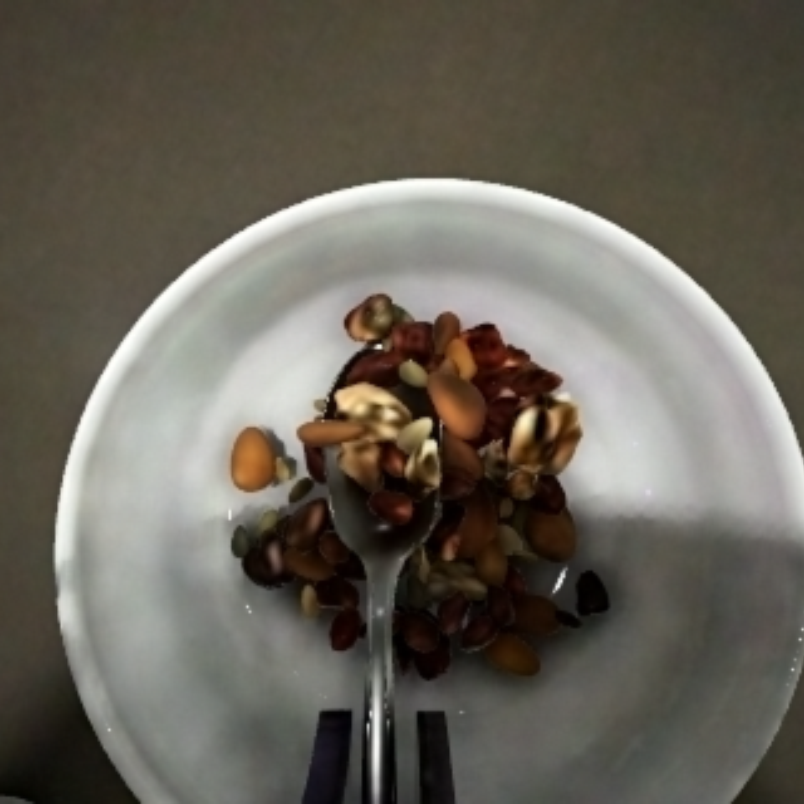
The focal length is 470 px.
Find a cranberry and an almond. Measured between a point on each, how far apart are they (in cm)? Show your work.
Cranberry: pixel (345, 624), depth ~ 13.7 cm
Almond: pixel (533, 616), depth ~ 14.3 cm
Difference across the image ~ 5.7 cm
Depth difference = 14.3 - 13.7 = 0.6 cm
Distance = sqrt(difference across the image**2 + depth difference**2) = sqrt(5.7**2 + 0.6**2) = 5.7 cm
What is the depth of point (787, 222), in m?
0.180
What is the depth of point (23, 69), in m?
0.187
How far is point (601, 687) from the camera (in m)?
0.131
